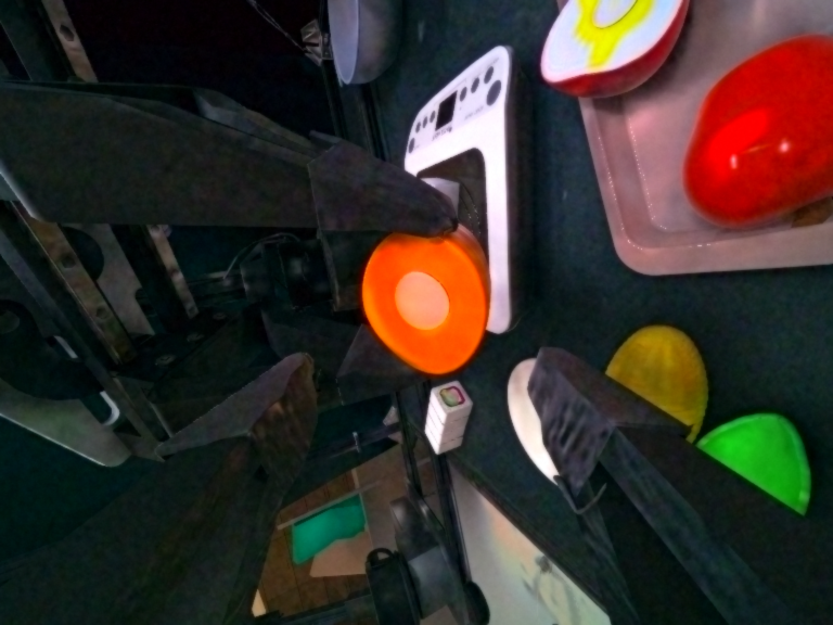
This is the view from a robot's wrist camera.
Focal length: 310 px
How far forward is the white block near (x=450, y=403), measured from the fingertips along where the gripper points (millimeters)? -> Around 186 millimetres forward.
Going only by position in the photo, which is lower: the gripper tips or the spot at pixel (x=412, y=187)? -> The gripper tips are lower in the photo.
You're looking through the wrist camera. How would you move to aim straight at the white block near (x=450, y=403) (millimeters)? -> 36 millimetres right and 219 millimetres down should do it.
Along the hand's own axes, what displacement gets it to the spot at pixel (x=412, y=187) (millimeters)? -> The fingertips will meet the spot at pixel (x=412, y=187) after a gripper-frame move of 3 millimetres left, 42 millimetres up and 10 millimetres forward.
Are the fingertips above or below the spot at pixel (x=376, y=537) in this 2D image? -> The fingertips appear above the spot at pixel (x=376, y=537) in the 2D image.
